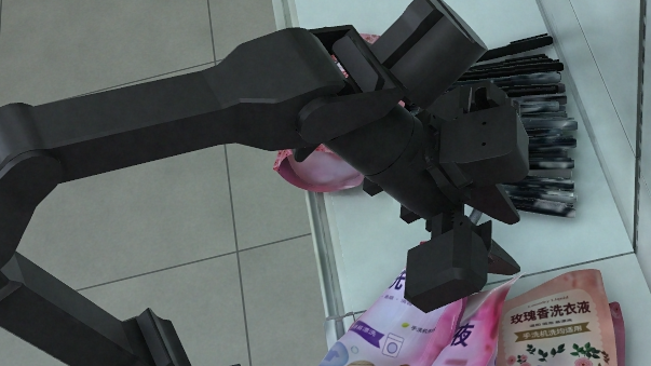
The distance from the camera to the black pen located at 528,44 is 1.190 meters.
The point at 113,113 sits 0.679 meters from the camera.
The camera depth at the point at 401,190 is 0.805 meters.
The real-world distance between the black pen located at 528,44 and the point at 83,308 is approximately 0.598 meters.
